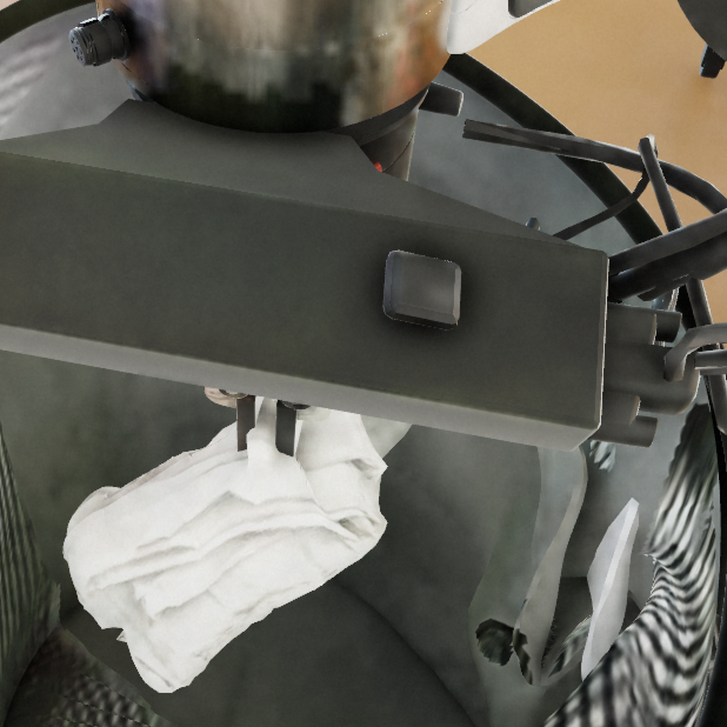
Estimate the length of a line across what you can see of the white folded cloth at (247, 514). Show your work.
Physical span: about 6.8 cm
Edges: (199, 449), (305, 594)
Apparent span = sqrt((305 - 199)^2 + (594 - 449)^2) = 180 px
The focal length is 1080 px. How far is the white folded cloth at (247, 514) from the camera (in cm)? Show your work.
Distance = focal length * physical span / apparent span = 1080 * 6.8 / 180 = 40.8 cm
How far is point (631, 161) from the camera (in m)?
0.262
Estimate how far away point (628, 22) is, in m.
1.973
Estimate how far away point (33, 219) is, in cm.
21.8
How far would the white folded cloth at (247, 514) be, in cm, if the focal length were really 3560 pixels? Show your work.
Distance = focal length * physical span / apparent span = 3560 * 6.8 / 180 = 134.5 cm
